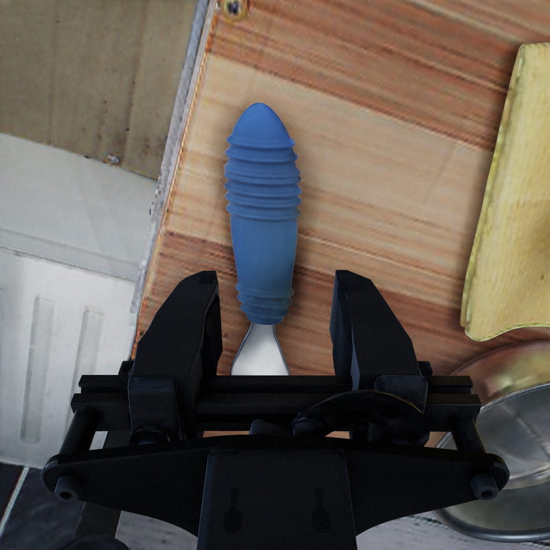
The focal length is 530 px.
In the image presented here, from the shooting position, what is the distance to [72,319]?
0.205 metres

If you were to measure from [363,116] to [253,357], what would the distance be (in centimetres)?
9.7

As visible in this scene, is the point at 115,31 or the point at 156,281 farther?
the point at 115,31

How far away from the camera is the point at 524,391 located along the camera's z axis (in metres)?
0.188

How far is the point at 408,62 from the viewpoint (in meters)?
0.157

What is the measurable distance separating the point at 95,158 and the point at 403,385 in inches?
9.30

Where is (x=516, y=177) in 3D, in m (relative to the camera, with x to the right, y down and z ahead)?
(0.077, -0.031, 0.168)

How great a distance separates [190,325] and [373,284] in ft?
0.181

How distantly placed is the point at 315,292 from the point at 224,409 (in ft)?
0.265

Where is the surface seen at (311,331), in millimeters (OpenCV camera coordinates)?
(15, 23, 211)

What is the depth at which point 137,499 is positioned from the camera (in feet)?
0.394

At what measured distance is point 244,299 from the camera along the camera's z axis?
192 millimetres

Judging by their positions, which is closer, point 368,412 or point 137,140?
point 368,412

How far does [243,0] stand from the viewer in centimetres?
14.7

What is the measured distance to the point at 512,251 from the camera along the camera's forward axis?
182mm

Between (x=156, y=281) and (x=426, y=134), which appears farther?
(x=156, y=281)

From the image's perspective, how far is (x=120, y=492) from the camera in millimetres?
119
